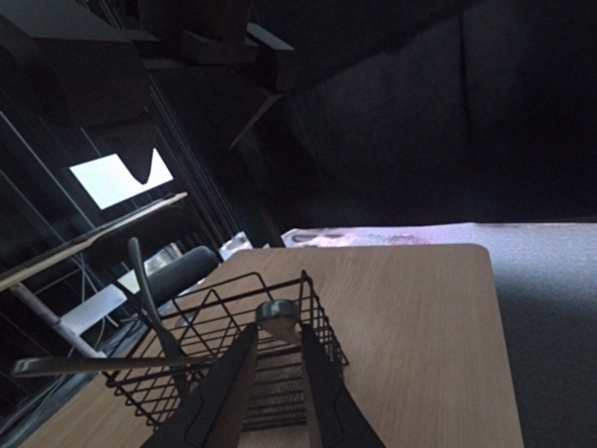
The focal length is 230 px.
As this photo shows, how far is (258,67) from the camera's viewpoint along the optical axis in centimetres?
19.3

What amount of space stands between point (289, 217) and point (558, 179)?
4.466 ft

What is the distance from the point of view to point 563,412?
59.3 cm

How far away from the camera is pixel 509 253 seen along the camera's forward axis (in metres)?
1.083

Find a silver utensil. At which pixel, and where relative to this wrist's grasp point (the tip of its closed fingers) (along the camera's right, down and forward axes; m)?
(164, 336), offset (-0.144, 0.077, 0.156)

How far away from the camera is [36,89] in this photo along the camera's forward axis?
0.265 feet

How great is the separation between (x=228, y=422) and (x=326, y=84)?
1262 mm

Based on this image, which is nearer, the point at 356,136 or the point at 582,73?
the point at 582,73

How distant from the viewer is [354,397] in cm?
24.3

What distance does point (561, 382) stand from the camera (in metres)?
0.642

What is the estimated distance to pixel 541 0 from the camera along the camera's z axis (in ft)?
2.183

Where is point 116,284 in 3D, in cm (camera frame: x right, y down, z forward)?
(-77.5, 26.0, 99.1)

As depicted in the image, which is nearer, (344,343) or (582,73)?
(344,343)

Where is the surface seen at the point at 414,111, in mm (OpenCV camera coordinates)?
(487, -473, 973)

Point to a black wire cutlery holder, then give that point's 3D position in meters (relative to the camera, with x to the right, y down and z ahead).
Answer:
(335, 361), at (0.036, 0.135, 0.228)

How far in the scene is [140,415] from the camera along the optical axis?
0.226 m

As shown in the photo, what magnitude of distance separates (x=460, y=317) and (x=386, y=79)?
39.69 inches

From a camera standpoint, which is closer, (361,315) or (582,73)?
(361,315)

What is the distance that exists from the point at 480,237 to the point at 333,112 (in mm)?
1019
